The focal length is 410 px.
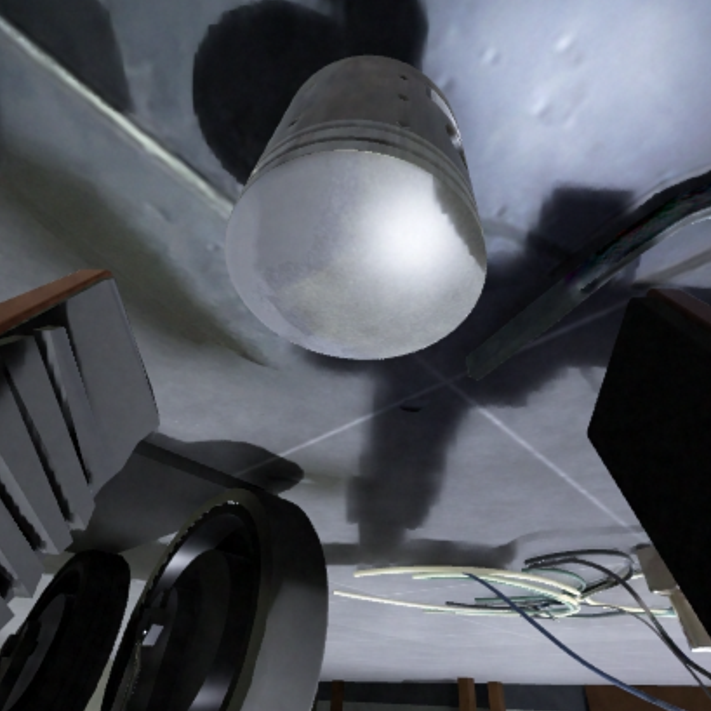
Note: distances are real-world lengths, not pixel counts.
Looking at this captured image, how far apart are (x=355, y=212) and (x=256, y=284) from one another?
0.029 metres

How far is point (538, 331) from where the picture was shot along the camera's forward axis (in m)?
0.164

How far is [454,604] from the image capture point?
2.168 feet

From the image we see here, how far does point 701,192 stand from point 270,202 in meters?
0.137

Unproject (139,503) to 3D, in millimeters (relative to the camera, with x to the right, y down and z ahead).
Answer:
(-183, 124, 368)

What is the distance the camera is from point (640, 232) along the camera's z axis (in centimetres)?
13.0

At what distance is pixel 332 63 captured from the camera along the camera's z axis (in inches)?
4.18

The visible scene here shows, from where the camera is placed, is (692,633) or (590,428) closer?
(590,428)

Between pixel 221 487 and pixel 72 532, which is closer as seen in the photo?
pixel 221 487

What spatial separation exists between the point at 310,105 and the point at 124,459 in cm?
7.9

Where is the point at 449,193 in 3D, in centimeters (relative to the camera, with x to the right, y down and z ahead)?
(1.7, -3.0, 7.1)

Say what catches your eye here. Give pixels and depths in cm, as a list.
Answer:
- silver piston [353,237]: 7.5 cm

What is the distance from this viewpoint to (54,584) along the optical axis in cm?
51.8

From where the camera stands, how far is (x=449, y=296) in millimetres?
87

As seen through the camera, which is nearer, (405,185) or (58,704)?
(405,185)

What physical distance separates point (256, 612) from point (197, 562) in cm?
9.7

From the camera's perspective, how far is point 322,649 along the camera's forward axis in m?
0.244

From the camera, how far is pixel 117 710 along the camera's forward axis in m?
0.256
